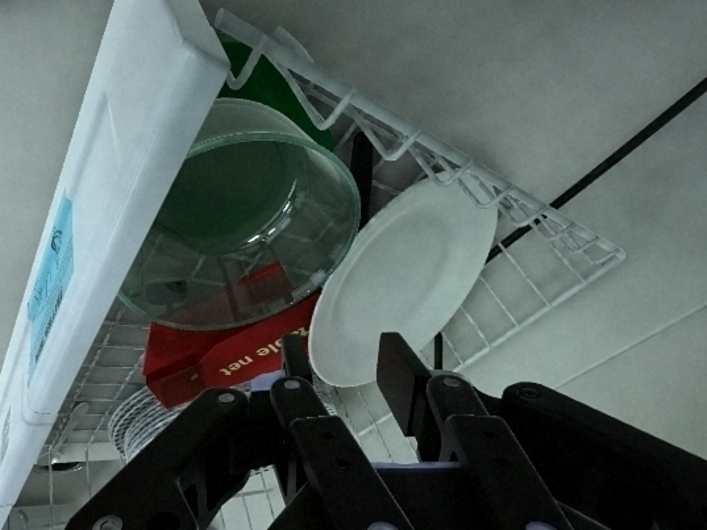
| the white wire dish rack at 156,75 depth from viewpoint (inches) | 5.2 |
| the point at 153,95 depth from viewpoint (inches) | 5.2 |
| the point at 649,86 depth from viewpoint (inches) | 17.8 |
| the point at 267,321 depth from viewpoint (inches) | 13.7 |
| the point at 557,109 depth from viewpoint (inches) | 16.6 |
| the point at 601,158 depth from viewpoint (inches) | 19.8 |
